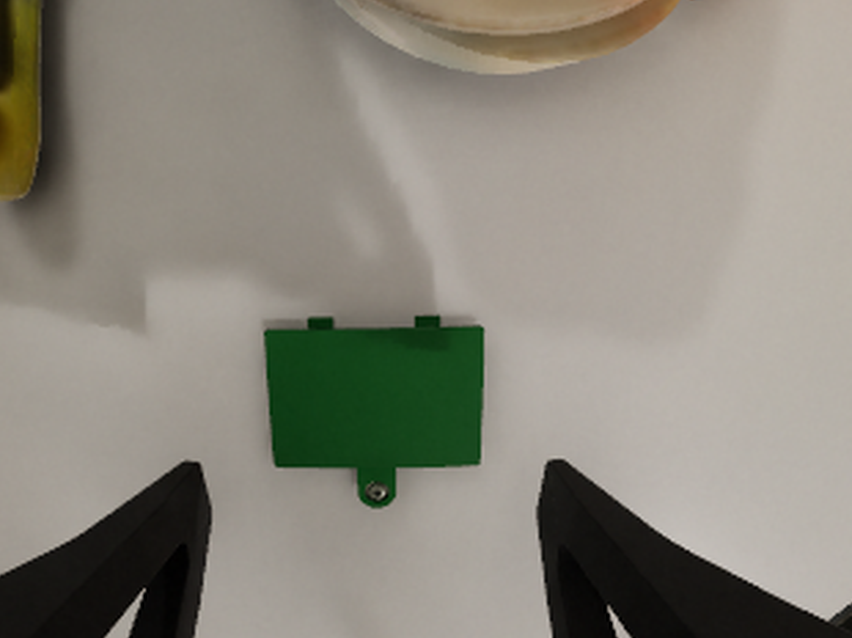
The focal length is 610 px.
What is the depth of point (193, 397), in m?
0.132
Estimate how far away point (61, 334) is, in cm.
13.2
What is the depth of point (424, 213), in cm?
12.5
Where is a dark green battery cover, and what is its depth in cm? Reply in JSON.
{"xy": [364, 427], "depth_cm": 12.8}
